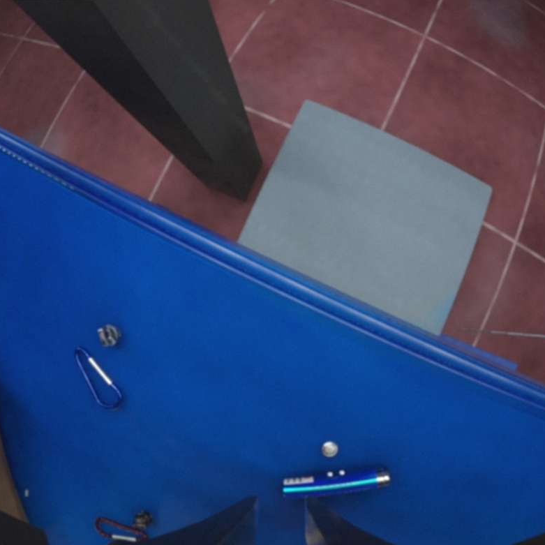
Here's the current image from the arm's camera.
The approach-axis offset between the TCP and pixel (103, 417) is 5.7 cm.
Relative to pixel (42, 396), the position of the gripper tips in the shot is lower.
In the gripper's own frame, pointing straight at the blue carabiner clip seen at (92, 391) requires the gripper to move up.
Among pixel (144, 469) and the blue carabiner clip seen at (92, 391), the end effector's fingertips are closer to pixel (144, 469).
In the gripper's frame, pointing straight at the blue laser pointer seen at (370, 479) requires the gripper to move down.
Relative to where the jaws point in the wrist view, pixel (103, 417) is 0.8 cm up.
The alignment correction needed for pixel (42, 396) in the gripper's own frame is 17.0 cm left and 1.4 cm up.
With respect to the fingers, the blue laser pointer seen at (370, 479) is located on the right.
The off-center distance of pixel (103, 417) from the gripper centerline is 11.7 cm left.
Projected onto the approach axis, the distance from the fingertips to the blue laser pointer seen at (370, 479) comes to 4.3 cm.
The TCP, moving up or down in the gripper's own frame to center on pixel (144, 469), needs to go 2.6 cm down.
